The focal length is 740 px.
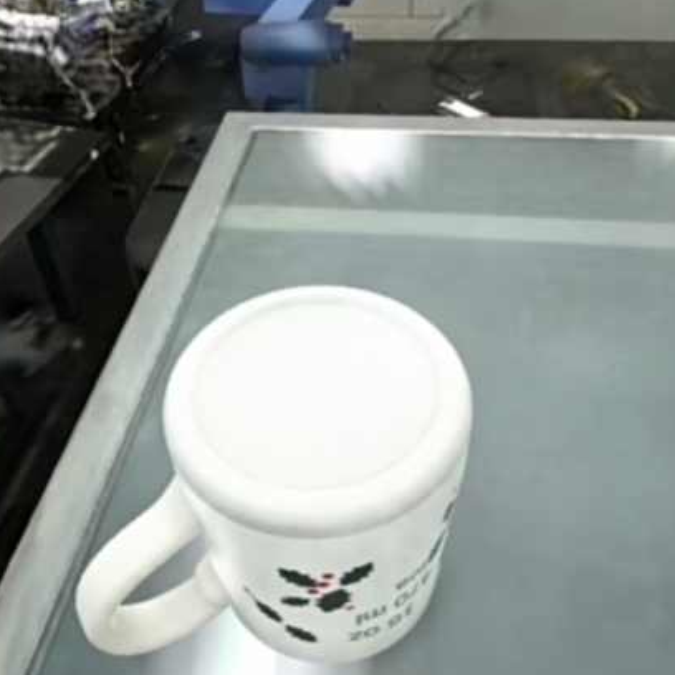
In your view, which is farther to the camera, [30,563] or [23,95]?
[23,95]

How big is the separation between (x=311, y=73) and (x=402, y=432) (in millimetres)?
1106

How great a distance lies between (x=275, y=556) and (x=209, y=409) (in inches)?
1.90

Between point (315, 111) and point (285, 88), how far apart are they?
0.475 meters

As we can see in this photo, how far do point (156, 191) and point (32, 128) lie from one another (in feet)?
1.024

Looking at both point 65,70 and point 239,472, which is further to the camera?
point 65,70

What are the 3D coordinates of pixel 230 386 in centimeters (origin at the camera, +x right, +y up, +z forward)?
(-3.5, -1.6, 24.1)

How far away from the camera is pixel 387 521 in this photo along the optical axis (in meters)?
0.213

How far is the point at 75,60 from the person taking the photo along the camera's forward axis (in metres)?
1.723

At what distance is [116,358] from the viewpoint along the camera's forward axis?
39.4 cm

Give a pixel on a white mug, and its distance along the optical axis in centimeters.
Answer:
(321, 561), 22.0 centimeters

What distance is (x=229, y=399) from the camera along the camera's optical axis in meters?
0.237

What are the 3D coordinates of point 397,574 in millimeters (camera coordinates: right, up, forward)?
(18, -74, 242)

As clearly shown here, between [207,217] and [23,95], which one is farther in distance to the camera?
[23,95]

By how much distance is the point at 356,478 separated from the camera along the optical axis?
0.216 metres

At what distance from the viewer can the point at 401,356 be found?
24.8cm

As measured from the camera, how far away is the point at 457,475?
23.3 centimetres

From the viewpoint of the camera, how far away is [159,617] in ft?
0.892
